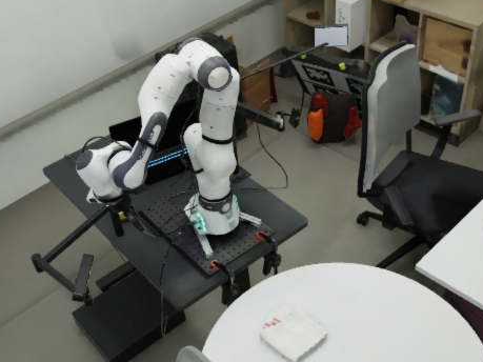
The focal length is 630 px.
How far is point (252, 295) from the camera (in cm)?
220.4
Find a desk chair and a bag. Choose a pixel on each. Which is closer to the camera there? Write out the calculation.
Desk chair: at (395, 82), depth: about 281.5 cm
Bag: at (333, 116), depth: about 382.3 cm
Compare the depths: 281.5 < 382.3
Closer: desk chair
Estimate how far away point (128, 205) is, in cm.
203.8
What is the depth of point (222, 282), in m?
2.202
